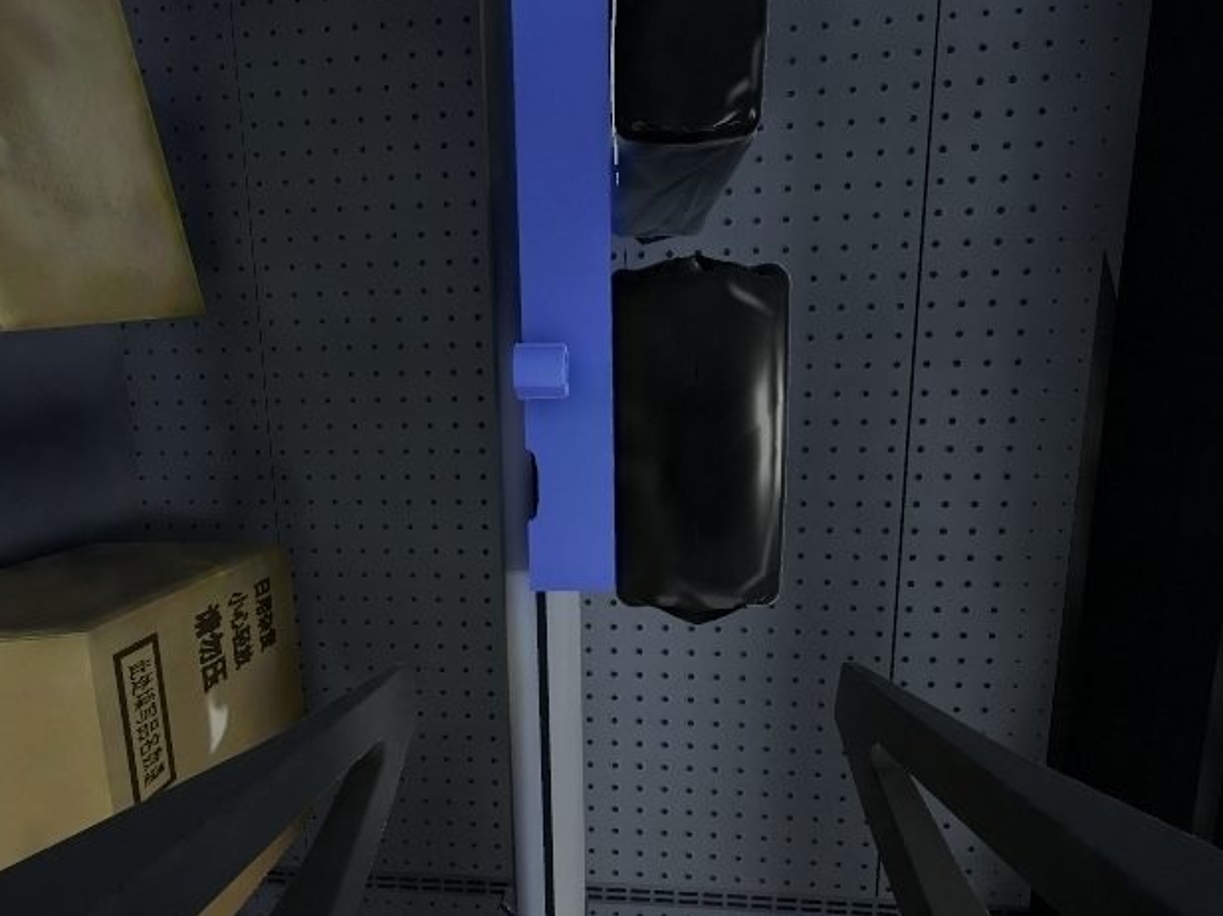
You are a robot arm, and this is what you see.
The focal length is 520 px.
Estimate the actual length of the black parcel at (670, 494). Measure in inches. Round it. 5 in
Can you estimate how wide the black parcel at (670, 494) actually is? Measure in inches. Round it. 2 in
